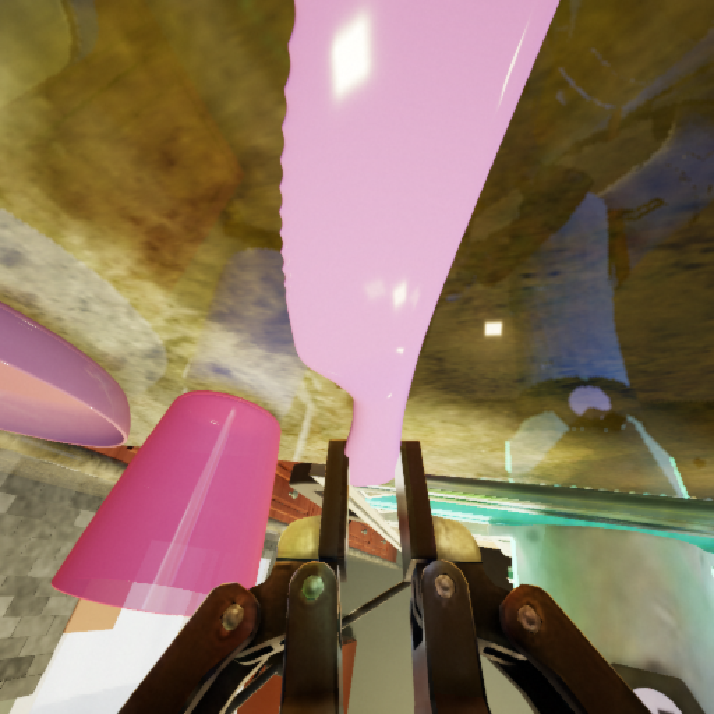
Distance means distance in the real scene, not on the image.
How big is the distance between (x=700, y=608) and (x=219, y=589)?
35.3 centimetres

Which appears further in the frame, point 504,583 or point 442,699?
point 504,583

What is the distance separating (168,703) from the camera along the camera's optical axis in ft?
0.218

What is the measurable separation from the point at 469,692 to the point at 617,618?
0.268m

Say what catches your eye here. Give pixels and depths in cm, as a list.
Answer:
- magenta cup (180,545): 12.2 cm
- plastic knife (370,289): 4.5 cm

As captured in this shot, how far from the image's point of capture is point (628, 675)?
0.741 feet

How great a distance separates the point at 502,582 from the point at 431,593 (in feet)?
2.660

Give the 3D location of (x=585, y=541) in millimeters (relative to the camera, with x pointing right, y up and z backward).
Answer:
(180, -146, -268)

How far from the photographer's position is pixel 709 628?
0.800 feet

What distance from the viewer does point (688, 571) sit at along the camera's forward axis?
25.4 centimetres

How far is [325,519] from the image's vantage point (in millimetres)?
96

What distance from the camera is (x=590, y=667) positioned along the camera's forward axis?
70 millimetres

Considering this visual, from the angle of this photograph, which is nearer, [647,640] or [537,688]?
[537,688]

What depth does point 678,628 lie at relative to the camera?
235 mm

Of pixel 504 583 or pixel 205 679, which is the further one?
pixel 504 583

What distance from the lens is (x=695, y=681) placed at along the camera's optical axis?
0.732ft

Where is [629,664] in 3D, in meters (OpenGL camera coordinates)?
(0.185, -0.209, -0.230)
